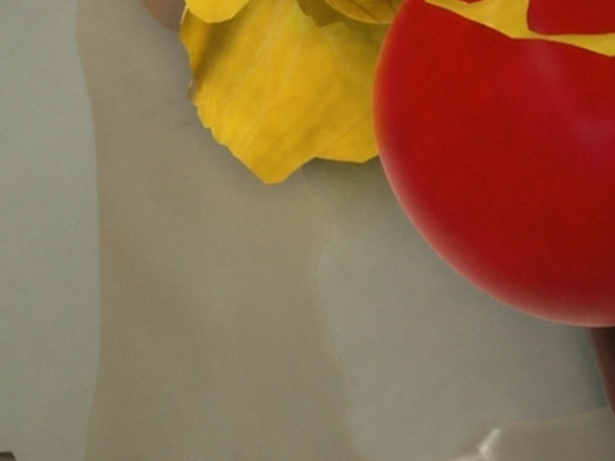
Looking through the camera, the point at column 436, row 46 is about 15.4 cm away.
The Euclidean distance from the point at column 66, row 275 to the point at column 578, row 253 measures 11.8 cm.
The distance from the camera to the point at column 268, row 49 is 22.9 cm.
